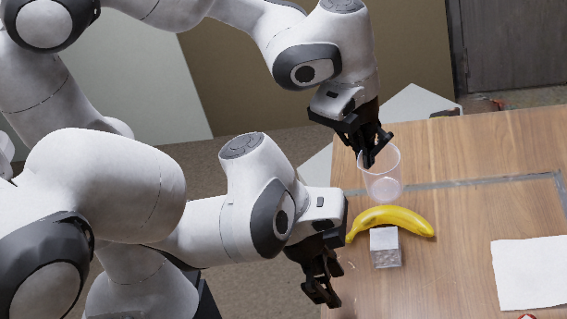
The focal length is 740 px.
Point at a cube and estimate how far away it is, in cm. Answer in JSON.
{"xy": [384, 253], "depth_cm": 134.7}
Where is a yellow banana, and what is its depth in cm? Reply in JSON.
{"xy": [368, 219], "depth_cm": 143.5}
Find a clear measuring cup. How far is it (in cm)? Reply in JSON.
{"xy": [389, 173], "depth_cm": 130.7}
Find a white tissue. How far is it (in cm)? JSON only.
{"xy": [546, 276], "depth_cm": 128.4}
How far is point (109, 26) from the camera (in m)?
2.89
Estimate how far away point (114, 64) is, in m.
3.00
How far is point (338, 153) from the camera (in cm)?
165.0
